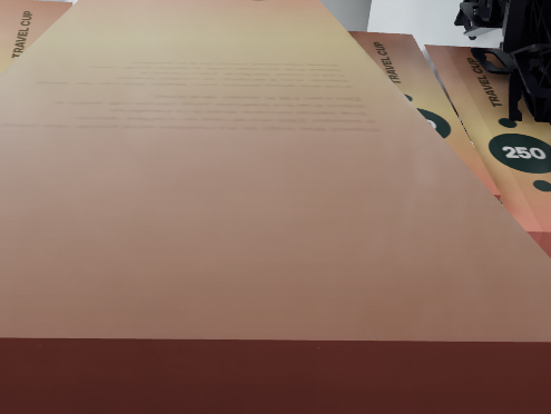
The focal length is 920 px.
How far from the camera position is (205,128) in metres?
0.099

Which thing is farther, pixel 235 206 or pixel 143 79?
pixel 143 79

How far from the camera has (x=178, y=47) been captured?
5.69 inches

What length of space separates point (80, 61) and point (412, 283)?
0.083 m

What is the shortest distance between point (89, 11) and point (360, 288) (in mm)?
133

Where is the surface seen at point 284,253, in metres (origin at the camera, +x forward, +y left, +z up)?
(0.067, -0.001, -0.003)

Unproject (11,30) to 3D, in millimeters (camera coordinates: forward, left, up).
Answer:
(548, 161, 107)

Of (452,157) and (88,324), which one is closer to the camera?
(88,324)

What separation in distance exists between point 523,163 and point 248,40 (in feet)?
1.196

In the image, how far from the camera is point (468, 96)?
543 millimetres

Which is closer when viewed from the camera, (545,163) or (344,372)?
(344,372)

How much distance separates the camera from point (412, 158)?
90mm

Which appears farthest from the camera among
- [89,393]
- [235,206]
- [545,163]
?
[545,163]

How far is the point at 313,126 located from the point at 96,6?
101mm

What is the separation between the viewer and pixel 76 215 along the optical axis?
0.072 metres

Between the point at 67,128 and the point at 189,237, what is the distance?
3.4 cm

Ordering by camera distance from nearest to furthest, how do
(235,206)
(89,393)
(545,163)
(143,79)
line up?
(89,393), (235,206), (143,79), (545,163)

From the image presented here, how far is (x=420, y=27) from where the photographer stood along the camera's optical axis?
78.1cm

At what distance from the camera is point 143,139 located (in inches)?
3.69

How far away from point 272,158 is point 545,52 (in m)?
0.460

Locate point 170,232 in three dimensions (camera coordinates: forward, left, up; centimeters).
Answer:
(7.0, 0.8, -0.2)

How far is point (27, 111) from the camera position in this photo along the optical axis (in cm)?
10.3

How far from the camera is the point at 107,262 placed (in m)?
0.064
